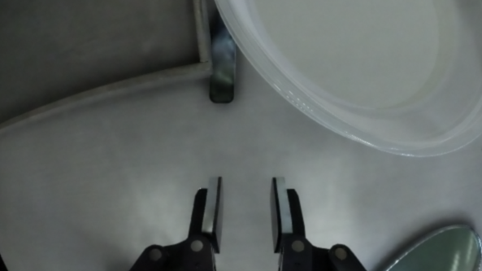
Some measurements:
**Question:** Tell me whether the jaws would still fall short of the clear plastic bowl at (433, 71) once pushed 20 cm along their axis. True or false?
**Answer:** false

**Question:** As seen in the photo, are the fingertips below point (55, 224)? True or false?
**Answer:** false

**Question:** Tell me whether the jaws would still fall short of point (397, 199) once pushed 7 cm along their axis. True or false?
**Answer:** false

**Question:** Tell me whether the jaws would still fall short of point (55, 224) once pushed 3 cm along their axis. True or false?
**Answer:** false

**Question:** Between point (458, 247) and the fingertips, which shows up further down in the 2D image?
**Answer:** point (458, 247)

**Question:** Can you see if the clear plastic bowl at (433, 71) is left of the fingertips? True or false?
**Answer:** false

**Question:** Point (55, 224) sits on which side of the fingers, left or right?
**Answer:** left

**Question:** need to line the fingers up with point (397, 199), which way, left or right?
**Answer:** right

